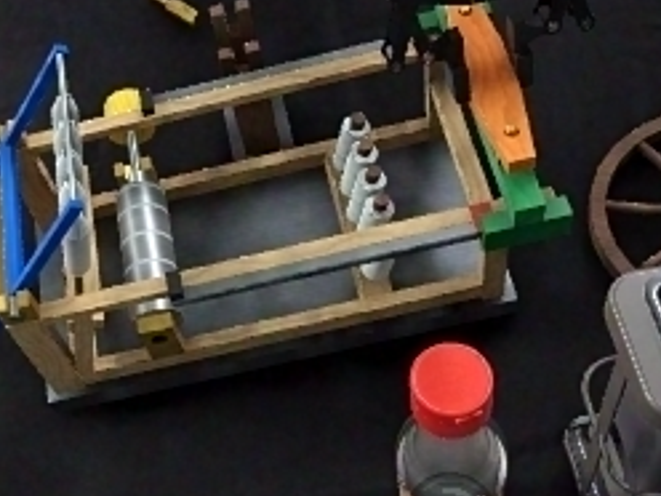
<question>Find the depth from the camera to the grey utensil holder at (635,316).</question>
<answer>39.6 centimetres</answer>
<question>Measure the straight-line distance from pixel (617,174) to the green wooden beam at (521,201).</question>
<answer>16.1 centimetres</answer>
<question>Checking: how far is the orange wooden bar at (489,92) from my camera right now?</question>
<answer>51.0 centimetres</answer>
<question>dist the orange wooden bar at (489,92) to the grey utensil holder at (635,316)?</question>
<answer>15.3 centimetres</answer>
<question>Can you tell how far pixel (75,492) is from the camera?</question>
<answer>56.4 centimetres</answer>
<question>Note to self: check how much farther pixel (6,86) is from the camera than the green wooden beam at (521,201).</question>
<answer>22.5 centimetres</answer>
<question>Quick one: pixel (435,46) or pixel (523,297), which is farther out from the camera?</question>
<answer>Pixel (523,297)</answer>
